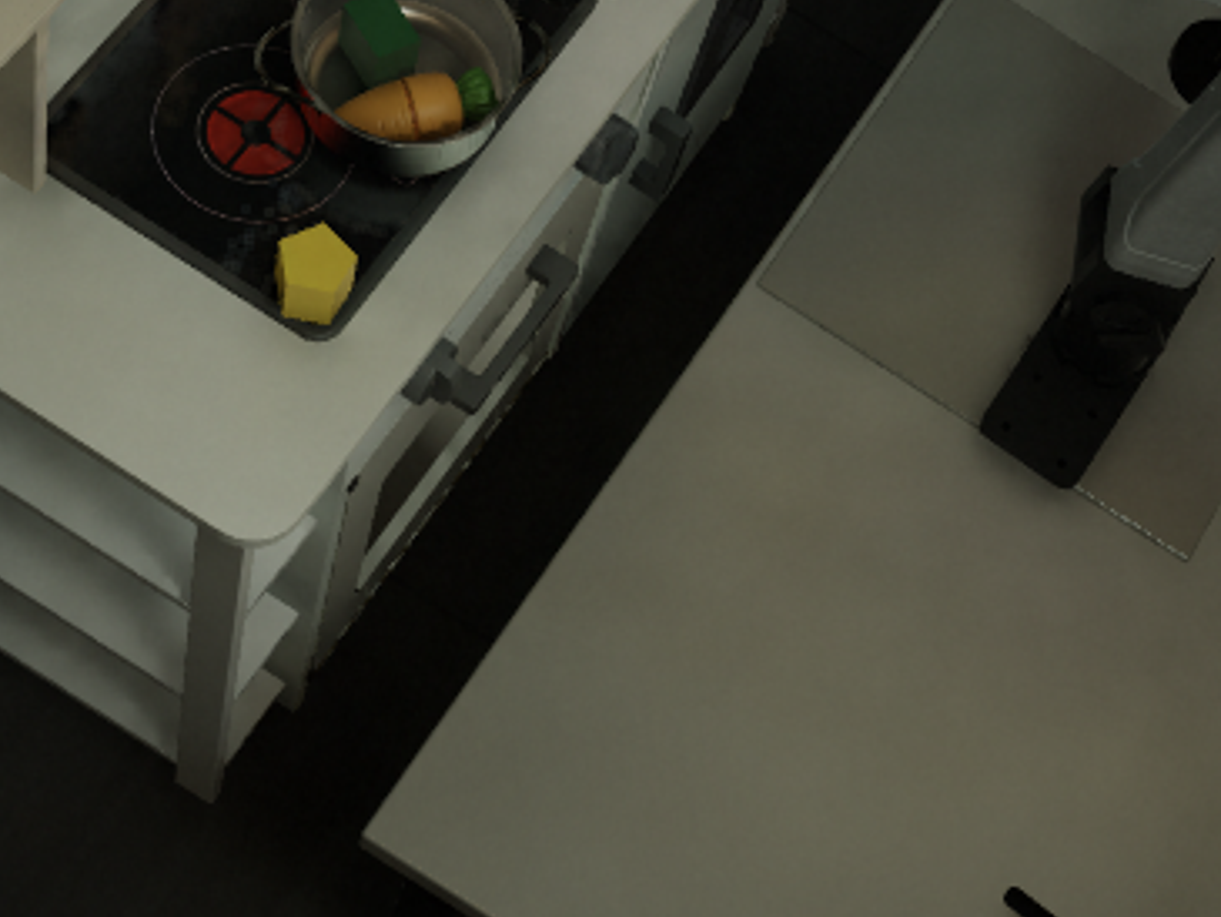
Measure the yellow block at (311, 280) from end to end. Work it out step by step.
Real size ≈ 5.3 cm
Edge pixels: (304, 320), (323, 224)
Size in the image = √((323 − 304)² + (320 − 224)²) = 98 px
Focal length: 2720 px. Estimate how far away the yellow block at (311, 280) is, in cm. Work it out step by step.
Depth = focal length × real size / size in the image = 2720 × 5.3 / 98 = 147.1 cm
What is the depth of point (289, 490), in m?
1.39
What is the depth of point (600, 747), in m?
1.51
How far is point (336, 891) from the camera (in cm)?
186.8
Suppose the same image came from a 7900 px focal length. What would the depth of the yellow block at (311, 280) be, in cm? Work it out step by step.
Depth = focal length × real size / size in the image = 7900 × 5.3 / 98 = 427.2 cm
